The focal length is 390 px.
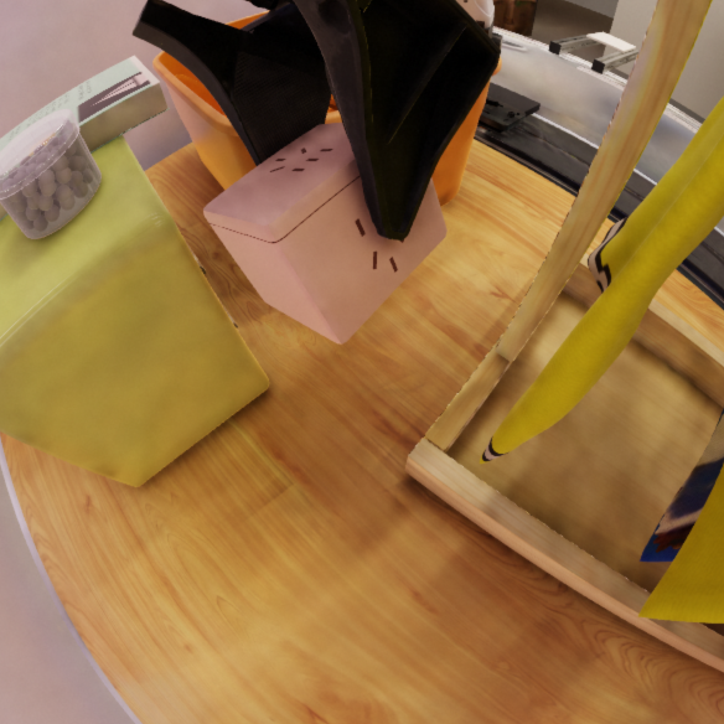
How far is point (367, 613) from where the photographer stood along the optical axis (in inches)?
9.33

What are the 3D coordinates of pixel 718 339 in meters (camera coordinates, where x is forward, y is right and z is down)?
(0.304, 0.393, -0.016)

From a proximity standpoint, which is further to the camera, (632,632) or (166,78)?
(166,78)

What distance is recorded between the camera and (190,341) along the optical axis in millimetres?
210

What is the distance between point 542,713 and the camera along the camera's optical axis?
0.185 metres

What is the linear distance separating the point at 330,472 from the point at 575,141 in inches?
21.95

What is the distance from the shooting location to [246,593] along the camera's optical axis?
0.246 m

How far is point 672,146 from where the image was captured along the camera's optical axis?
0.468 metres

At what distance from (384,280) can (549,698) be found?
12.35 inches

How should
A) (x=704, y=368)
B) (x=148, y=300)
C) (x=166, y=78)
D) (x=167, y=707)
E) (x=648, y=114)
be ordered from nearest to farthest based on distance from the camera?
(x=648, y=114)
(x=148, y=300)
(x=167, y=707)
(x=704, y=368)
(x=166, y=78)

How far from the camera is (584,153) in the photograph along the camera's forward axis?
440 mm

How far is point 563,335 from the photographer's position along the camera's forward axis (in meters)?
0.311

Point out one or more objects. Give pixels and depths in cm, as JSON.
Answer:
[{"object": "small pink box", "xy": [309, 191], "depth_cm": 10.9}, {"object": "round jar", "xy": [44, 201], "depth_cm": 13.4}, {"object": "green drawer cabinet", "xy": [148, 373], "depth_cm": 20.3}]

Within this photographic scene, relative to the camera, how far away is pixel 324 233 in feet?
0.388

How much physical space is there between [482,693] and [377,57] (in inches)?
14.05

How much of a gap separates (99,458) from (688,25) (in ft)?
1.171

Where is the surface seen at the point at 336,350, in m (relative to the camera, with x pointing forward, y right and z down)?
(0.330, -0.021, -0.010)

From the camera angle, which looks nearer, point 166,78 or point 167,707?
point 167,707
